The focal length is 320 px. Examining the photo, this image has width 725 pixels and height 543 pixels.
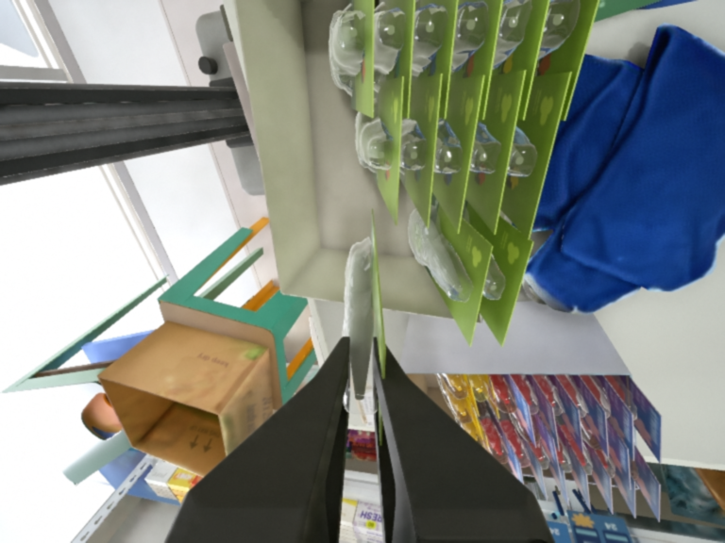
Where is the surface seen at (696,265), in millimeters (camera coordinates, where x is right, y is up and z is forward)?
(203, 4, 195)

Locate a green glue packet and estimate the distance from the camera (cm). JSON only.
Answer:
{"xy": [376, 156], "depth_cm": 14.3}

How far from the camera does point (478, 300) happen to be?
163 millimetres

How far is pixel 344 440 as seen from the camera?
3.92 inches

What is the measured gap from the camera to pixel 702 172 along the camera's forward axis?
0.172 metres

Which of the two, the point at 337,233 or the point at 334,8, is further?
the point at 337,233

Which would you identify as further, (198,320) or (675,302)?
(198,320)

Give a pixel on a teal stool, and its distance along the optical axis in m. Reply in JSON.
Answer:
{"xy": [201, 314], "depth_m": 0.781}

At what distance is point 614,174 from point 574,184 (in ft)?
0.064

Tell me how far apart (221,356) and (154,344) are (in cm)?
16.4

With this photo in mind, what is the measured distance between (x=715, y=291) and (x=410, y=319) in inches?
8.85

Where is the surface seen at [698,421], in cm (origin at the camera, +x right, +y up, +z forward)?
(30.3, -13.6, 29.0)

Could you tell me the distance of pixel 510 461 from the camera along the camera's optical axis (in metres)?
0.246

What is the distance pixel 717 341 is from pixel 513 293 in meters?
0.231

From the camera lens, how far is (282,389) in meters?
0.870

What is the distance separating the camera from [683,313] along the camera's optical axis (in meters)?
0.249

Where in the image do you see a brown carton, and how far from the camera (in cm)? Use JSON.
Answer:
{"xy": [177, 384], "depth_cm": 66.3}

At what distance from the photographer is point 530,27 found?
0.113 m

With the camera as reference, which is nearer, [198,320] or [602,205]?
[602,205]

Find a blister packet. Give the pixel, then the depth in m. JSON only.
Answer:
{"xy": [543, 433], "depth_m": 0.217}

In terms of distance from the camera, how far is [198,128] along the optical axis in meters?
0.622
